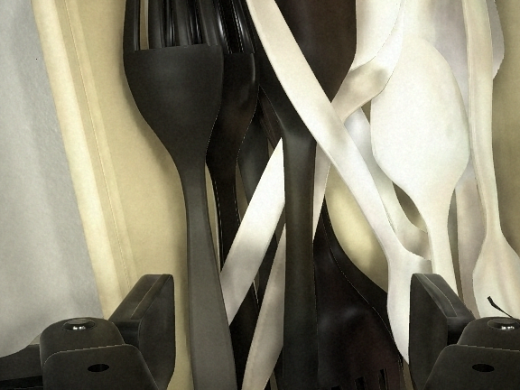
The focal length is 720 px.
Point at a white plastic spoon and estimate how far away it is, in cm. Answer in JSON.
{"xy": [412, 98], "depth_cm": 21.9}
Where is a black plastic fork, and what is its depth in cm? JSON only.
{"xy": [193, 95], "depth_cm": 20.1}
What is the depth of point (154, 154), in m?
0.218
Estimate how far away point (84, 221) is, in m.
0.193
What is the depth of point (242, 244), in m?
0.224
